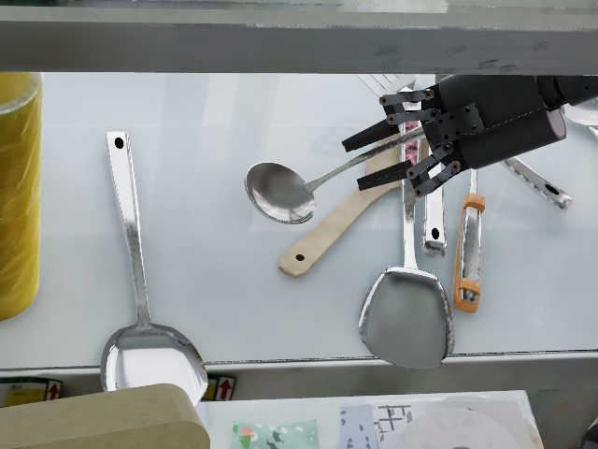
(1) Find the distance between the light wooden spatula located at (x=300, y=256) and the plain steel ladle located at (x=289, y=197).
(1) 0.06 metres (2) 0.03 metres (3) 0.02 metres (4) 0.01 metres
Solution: (1) 0.06 metres
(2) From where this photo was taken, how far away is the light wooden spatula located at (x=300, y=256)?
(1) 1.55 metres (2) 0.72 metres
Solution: (1) 1.55 metres
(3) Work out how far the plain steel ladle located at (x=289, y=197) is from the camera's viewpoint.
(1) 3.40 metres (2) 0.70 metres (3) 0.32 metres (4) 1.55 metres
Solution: (4) 1.55 metres
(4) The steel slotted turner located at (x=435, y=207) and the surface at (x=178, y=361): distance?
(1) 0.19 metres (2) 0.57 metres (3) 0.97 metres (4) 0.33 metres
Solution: (4) 0.33 metres
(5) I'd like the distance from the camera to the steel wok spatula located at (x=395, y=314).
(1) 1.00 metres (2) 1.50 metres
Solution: (2) 1.50 metres
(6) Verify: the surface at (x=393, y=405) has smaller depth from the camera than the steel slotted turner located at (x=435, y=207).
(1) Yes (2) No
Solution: (2) No
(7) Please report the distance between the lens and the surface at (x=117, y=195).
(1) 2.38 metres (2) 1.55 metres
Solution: (2) 1.55 metres
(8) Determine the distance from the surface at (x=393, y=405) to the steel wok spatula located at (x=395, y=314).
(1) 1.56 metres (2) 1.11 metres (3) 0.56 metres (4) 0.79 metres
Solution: (3) 0.56 metres
